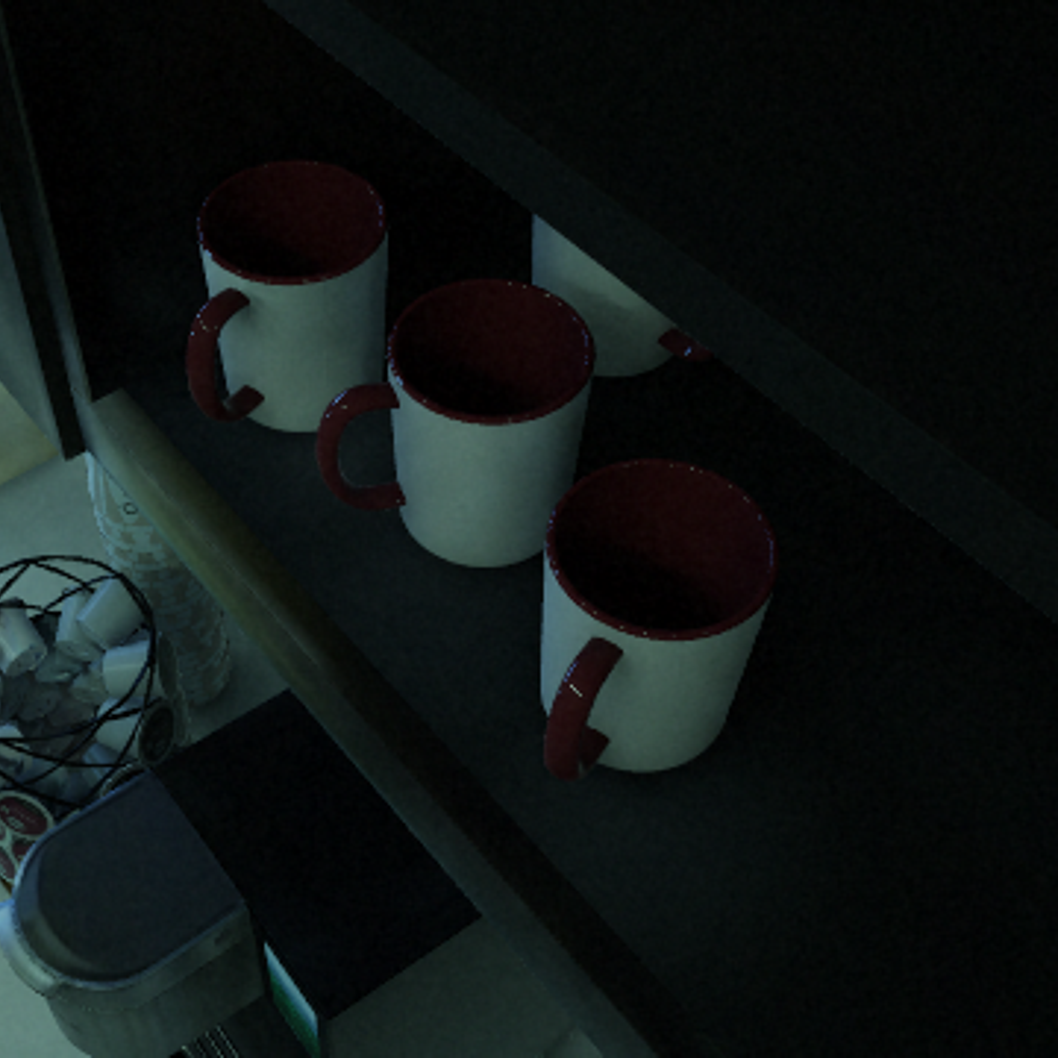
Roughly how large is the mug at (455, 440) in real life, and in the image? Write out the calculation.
Physical span ≈ 11.7 cm
Endpoints: (406, 528), (541, 288)
Span in the image = √((541 - 406)² + (528 - 288)²) = 275 px
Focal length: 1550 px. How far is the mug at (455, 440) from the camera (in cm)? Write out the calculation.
Distance = focal length × physical span / span in the image = 1550 × 11.7 / 275 = 65.9 cm
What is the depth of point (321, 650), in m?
0.637
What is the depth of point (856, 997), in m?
0.540
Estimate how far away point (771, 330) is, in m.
0.299
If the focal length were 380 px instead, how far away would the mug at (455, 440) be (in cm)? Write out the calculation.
Distance = focal length × physical span / span in the image = 380 × 11.7 / 275 = 16.2 cm
